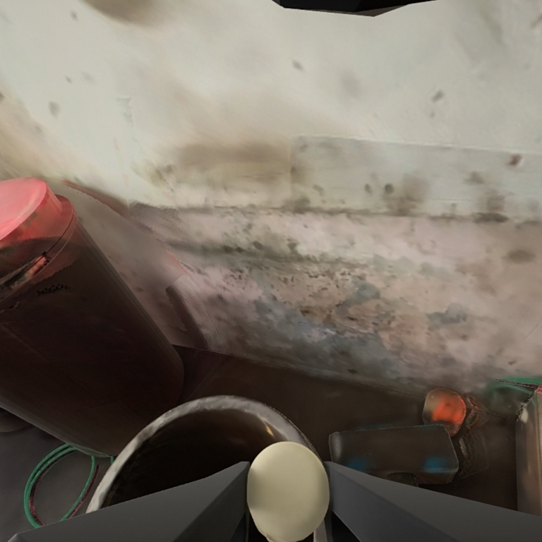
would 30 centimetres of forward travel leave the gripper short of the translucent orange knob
Nope
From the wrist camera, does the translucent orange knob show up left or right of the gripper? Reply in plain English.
That's right.
